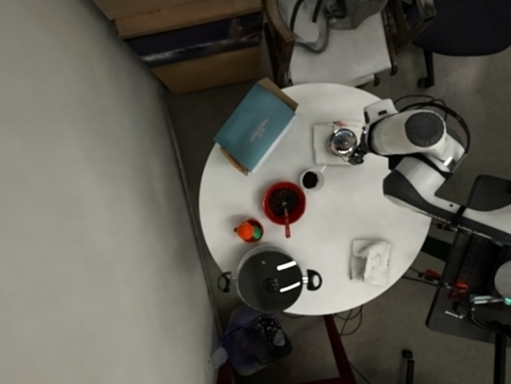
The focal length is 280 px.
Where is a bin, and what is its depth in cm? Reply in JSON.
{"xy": [255, 337], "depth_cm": 185.0}
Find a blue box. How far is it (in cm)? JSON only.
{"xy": [255, 124], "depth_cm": 86.4}
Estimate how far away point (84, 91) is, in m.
0.83
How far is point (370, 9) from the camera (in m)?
1.02
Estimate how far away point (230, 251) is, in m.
1.11
